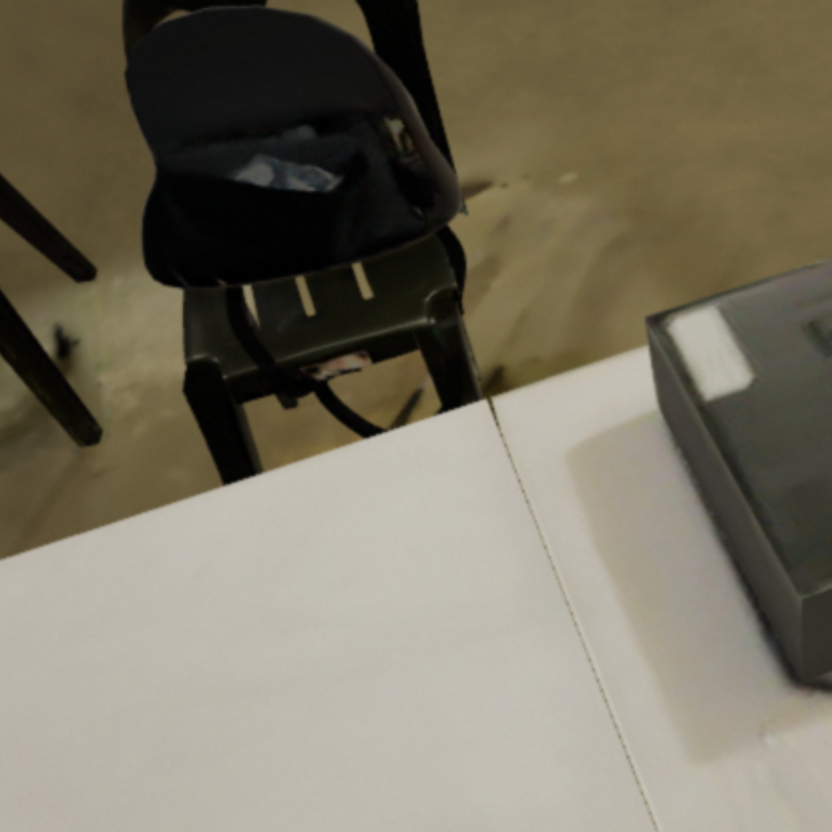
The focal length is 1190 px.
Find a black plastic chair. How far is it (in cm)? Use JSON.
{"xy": [332, 334], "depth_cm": 153.2}
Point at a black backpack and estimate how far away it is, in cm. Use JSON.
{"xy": [328, 127], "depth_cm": 156.1}
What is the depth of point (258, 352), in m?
1.52
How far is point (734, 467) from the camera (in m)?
0.74
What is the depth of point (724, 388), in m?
0.78
